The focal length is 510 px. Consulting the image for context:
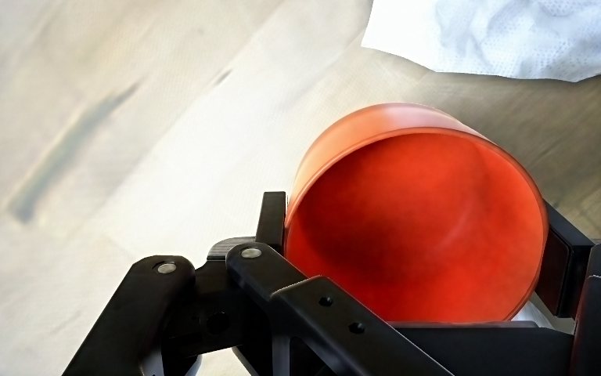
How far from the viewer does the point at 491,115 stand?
0.23 meters

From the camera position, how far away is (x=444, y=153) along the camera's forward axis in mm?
176

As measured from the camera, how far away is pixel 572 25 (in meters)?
0.21

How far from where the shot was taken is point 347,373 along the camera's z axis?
0.263 feet

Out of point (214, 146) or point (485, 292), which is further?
point (214, 146)

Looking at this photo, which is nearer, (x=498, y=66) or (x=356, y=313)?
(x=356, y=313)

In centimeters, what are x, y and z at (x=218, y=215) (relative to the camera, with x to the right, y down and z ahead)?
(-4.0, 1.4, 25.2)

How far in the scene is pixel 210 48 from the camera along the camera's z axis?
22.2 centimetres

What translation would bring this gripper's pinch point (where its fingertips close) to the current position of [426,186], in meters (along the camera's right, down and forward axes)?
(0.013, -0.008, 0.009)

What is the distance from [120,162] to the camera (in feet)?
0.79

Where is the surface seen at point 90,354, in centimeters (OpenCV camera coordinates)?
(-3.5, 2.8, 8.6)

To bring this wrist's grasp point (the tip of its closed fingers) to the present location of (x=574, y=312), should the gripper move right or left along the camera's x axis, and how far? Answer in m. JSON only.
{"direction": "right", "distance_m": 0.037}

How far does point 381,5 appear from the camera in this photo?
207 millimetres

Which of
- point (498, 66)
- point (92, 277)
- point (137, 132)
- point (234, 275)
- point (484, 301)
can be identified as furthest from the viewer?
point (92, 277)

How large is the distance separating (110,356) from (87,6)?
0.581 ft

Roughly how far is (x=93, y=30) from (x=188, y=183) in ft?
0.26

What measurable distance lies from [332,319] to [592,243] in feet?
0.26

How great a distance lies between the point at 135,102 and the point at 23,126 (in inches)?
2.14

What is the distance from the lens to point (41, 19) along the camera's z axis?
8.58 inches

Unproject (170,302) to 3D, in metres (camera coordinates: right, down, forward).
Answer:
(-0.026, 0.023, 0.103)

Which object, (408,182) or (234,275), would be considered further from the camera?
(408,182)

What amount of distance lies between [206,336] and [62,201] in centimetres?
16.5

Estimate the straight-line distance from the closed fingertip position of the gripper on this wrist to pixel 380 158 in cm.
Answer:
1.8

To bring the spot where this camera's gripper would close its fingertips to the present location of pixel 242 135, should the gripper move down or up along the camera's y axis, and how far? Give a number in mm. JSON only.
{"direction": "up", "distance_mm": 31}

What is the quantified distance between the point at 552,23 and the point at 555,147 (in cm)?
5.8

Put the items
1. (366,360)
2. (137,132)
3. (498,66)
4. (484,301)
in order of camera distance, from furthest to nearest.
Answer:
(137,132) → (498,66) → (484,301) → (366,360)

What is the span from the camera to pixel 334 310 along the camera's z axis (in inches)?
3.56
